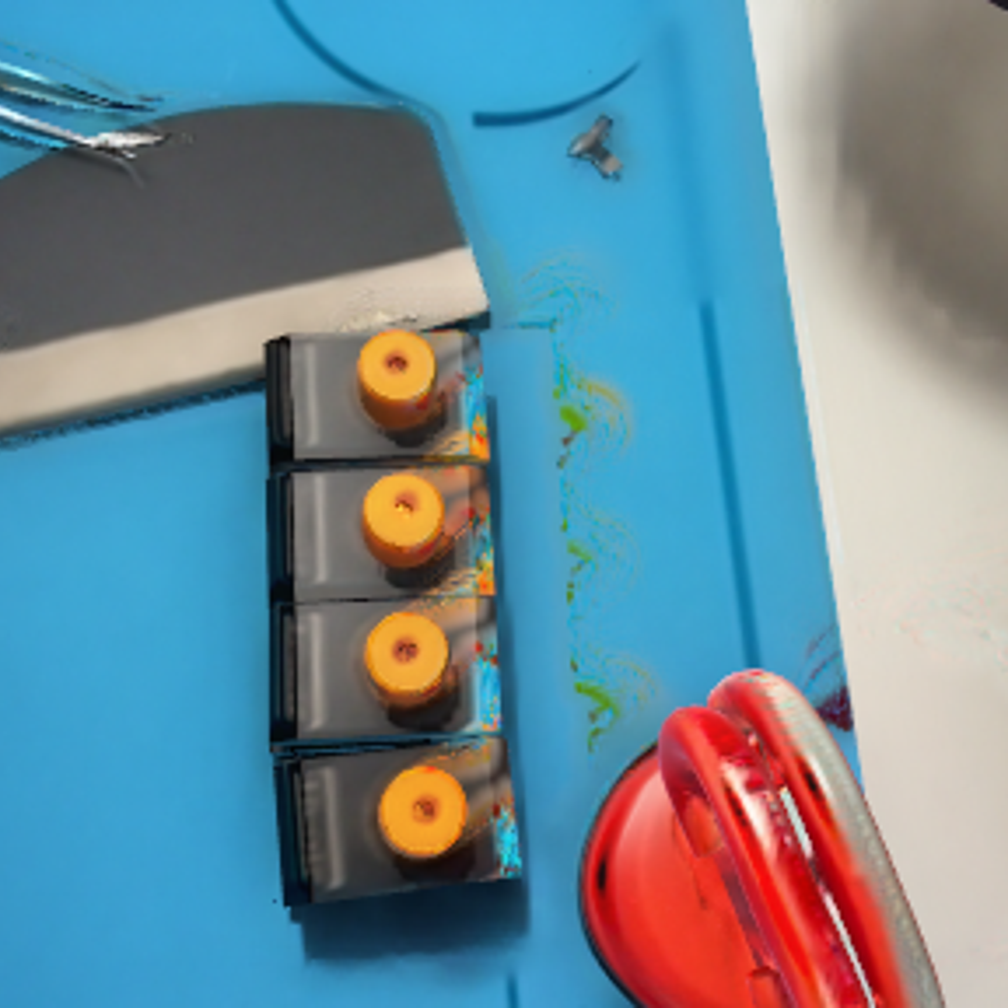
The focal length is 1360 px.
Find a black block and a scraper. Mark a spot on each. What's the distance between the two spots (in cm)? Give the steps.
Black block: pixel (393, 526), depth ≈ 21.3 cm
Scraper: pixel (127, 246), depth ≈ 25.2 cm
Difference across the image ≈ 7.6 cm
Depth difference = 25.2 - 21.3 = 3.9 cm
Distance = √(difference across the image² + depth difference²) = √(7.6² + 3.9²) = 8.5 cm
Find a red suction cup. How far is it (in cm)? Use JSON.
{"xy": [782, 866], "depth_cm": 17.9}
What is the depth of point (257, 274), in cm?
25.4
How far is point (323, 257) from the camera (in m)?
0.257
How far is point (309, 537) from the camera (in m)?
0.223
